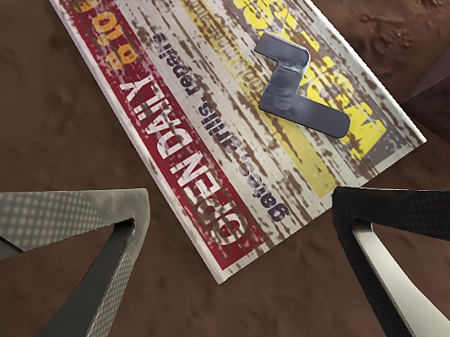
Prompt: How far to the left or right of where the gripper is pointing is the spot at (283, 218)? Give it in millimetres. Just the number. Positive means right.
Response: +57

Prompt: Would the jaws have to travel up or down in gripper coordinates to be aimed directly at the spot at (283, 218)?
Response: down

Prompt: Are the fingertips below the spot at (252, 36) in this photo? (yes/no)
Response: Yes.

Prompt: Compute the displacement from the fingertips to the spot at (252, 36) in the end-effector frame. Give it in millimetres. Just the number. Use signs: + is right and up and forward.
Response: [+28, +117, +250]

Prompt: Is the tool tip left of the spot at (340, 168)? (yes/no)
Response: Yes.

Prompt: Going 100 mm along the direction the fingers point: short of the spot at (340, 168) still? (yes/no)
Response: Yes.

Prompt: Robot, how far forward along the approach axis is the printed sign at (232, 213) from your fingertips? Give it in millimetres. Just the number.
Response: 139

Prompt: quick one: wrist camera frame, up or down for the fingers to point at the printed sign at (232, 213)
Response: down

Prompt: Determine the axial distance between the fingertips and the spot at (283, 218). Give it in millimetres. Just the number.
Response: 135

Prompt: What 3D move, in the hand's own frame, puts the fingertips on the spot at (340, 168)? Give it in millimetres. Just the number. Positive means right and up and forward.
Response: [+126, -38, +162]

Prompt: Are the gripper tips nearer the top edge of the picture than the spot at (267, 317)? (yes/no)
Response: Yes.

